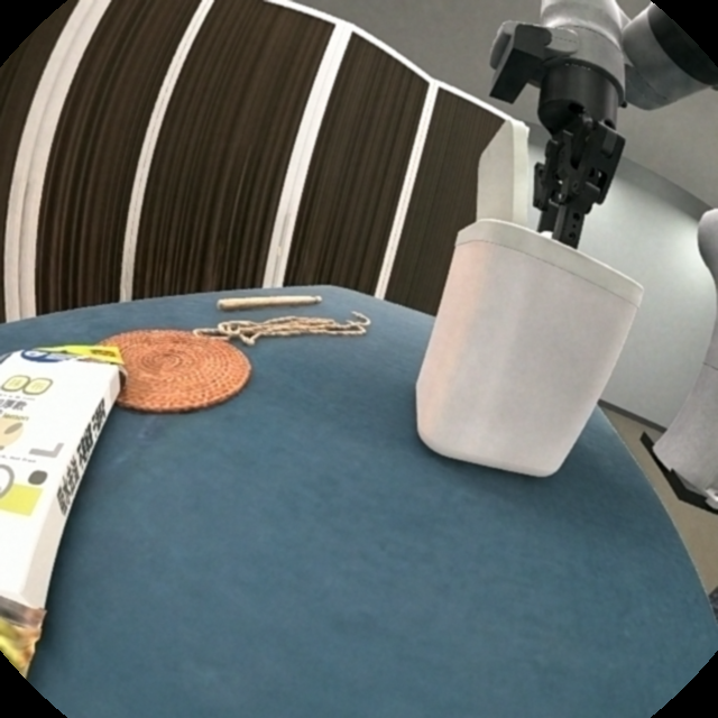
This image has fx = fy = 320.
Depth to the light wooden stick at (257, 303), please. [inches] Just the number. 18.7
In this picture, how far from the camera is pixel (526, 64) (inches)? Just the number. 5.8
how far away is pixel (491, 247) from the camera in this shot
[inches] Just the number. 6.8
The beige twisted rope at (332, 325) is how far from the camera (inches)? Just the number. 18.1
